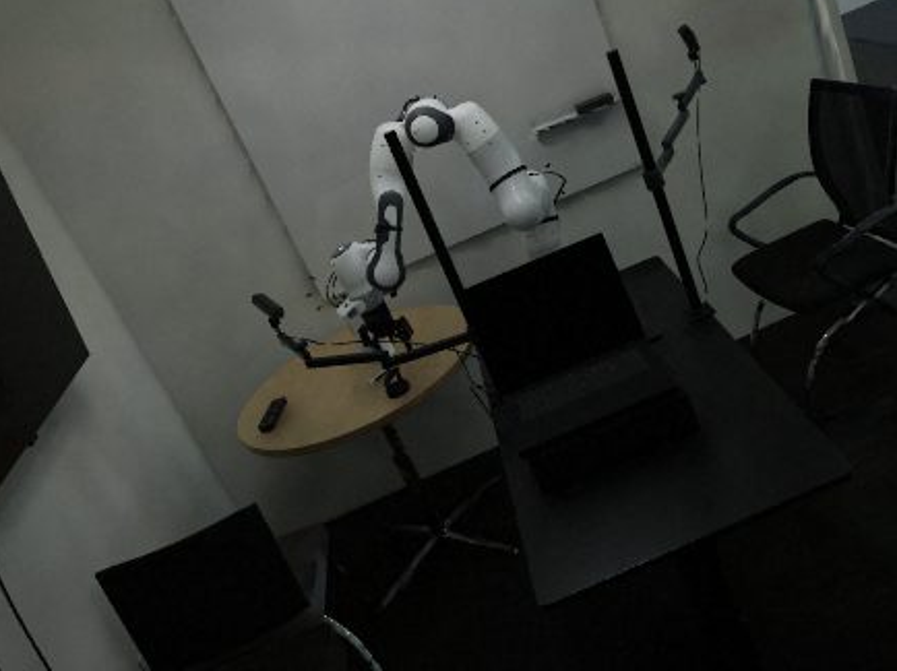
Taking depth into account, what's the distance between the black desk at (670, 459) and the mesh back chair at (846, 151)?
1.55 m
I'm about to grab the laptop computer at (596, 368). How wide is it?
0.35 m
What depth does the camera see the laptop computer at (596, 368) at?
2.01 m
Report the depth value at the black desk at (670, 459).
1.82 m
